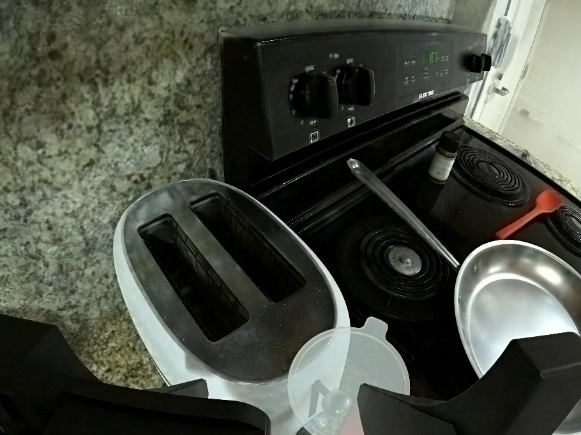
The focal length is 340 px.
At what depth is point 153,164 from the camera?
1.201 ft

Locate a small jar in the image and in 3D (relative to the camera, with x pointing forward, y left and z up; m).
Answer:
[440,173], at (0.622, -0.296, 0.092)

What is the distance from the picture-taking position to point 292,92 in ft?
1.132

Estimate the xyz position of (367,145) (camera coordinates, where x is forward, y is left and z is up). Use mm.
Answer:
(549, -128, 122)

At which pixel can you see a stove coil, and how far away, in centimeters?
[401,256], 47.5 centimeters

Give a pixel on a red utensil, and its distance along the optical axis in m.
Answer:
(543,199), 0.626 m

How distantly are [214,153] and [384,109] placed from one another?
10.10 inches

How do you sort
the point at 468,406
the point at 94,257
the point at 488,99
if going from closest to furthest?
the point at 468,406
the point at 94,257
the point at 488,99

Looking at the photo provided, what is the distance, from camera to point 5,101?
0.204 meters

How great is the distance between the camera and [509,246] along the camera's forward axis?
452 millimetres

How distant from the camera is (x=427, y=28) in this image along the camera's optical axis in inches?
19.89

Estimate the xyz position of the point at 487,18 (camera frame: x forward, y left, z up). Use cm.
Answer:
(81.4, -61.1, 64.3)

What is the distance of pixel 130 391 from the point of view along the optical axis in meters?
0.037

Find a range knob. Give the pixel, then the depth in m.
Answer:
[323, 105], 0.354 m

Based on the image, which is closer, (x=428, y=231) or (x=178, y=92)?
(x=178, y=92)

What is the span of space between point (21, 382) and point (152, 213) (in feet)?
1.007

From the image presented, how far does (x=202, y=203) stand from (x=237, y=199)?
3.9cm

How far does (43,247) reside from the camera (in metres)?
0.303

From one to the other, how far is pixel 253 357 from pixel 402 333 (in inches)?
9.67

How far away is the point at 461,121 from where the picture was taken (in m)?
0.861

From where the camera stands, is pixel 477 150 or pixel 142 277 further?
pixel 477 150
